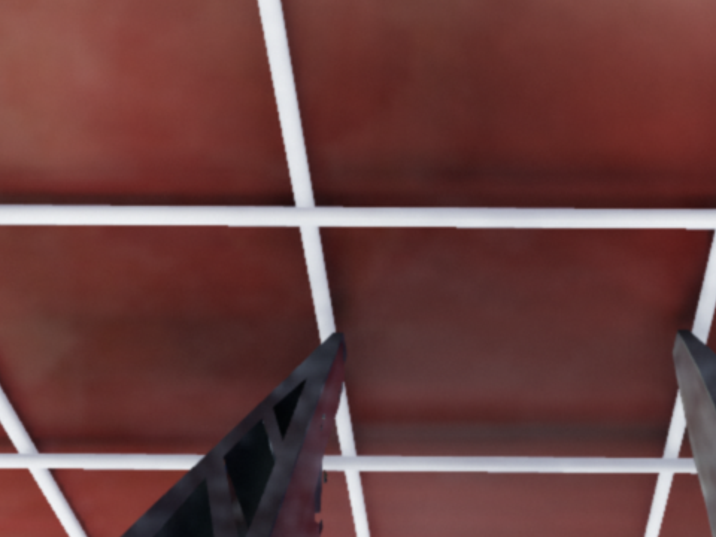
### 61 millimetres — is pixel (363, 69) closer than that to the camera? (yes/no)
No

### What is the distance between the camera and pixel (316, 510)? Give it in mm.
104 millimetres

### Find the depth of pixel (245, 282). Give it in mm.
114 millimetres

